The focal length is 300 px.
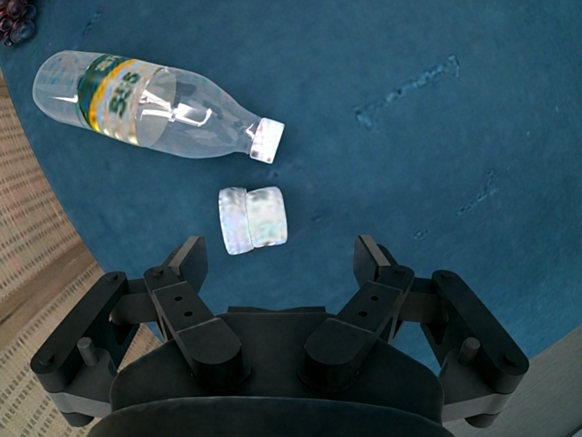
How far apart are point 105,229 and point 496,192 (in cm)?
42.0

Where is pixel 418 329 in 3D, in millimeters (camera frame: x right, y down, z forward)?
(155, 134, 323)

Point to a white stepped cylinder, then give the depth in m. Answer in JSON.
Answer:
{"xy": [266, 207], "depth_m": 0.223}

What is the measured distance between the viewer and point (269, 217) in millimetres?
223

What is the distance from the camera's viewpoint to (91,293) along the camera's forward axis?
8.9 centimetres

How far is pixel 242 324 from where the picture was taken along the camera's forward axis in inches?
3.23

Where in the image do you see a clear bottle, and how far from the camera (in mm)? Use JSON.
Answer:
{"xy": [152, 100], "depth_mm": 176}

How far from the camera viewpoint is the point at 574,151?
24.3 cm

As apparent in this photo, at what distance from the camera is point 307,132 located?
9.76 inches

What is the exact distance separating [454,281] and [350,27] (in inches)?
8.66

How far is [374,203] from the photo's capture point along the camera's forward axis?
0.269 m

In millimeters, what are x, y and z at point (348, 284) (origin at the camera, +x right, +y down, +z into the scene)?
(59, 68, 300)

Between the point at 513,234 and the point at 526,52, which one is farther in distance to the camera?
the point at 513,234

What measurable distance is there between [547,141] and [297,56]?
289mm

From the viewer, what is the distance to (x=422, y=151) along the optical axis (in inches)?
9.90

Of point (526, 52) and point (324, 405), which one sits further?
point (526, 52)

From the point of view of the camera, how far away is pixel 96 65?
17.2 cm

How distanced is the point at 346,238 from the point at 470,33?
0.782ft

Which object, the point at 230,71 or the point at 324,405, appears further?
the point at 230,71
